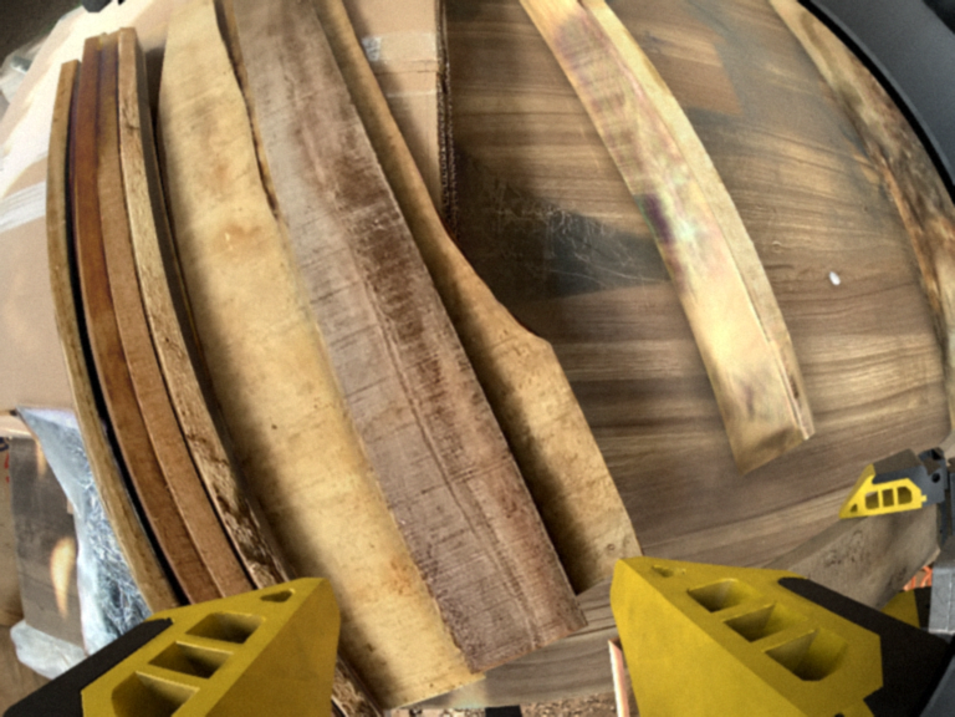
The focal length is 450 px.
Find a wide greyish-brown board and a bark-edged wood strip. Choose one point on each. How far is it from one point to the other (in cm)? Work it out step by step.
Wide greyish-brown board: pixel (454, 548), depth ≈ 22.0 cm
Bark-edged wood strip: pixel (229, 478), depth ≈ 21.4 cm
Offset in the image plane ≈ 12.7 cm
Depth offset = 22.0 - 21.4 = 0.6 cm
Total distance = sqrt(offset in the image plane^2 + depth offset^2) = sqrt(12.7^2 + 0.6^2) = 12.7 cm
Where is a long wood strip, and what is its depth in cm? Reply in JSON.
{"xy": [706, 289], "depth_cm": 34.8}
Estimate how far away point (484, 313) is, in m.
0.262
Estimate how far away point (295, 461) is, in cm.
24.1
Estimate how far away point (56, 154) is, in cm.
23.7
